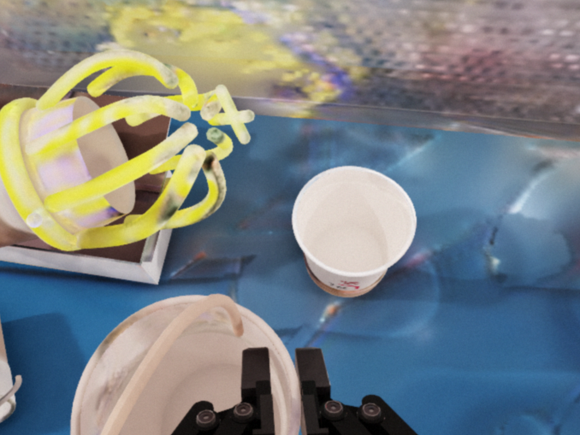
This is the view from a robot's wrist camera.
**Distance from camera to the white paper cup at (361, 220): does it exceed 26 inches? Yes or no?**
no

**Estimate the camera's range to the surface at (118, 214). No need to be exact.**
13 inches

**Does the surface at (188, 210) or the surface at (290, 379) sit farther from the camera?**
the surface at (188, 210)

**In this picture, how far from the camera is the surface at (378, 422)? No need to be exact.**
6 inches

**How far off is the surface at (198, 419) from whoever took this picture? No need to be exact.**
6 inches

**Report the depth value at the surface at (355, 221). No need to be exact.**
15 inches

